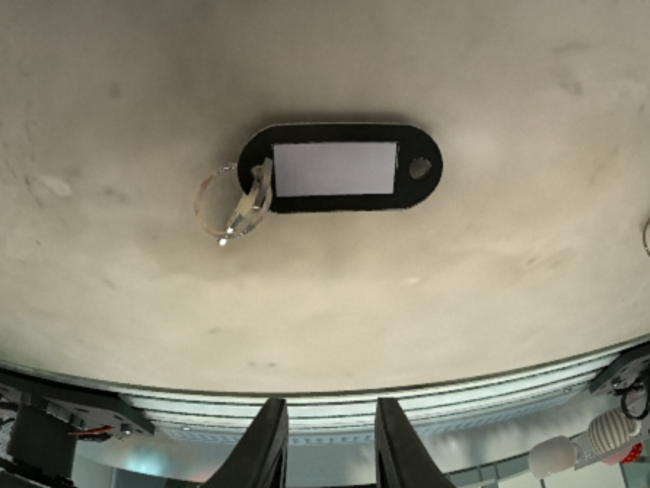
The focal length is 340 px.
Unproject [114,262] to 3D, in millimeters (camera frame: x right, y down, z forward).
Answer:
(-76, 7, 106)

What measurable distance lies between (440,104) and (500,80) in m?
0.017

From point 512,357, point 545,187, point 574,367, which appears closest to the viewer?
point 545,187

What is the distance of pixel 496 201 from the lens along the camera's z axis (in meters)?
0.094

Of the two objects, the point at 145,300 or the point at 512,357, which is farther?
the point at 512,357

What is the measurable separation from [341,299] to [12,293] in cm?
16.5

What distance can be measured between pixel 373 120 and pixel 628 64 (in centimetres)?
8.0

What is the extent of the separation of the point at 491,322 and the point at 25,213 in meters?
0.200

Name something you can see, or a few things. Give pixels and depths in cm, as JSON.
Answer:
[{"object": "keys", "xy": [305, 181], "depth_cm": 8.0}]

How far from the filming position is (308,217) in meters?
0.096

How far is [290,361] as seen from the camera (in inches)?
6.21

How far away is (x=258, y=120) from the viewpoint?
0.246 feet

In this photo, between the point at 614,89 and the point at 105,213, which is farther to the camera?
the point at 105,213

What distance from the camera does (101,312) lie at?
12.7cm

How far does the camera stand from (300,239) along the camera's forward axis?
0.102 metres

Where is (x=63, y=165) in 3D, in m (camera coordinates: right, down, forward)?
(-0.077, -0.023, 0.077)

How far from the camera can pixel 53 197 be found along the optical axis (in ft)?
0.277

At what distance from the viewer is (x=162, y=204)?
3.55 inches
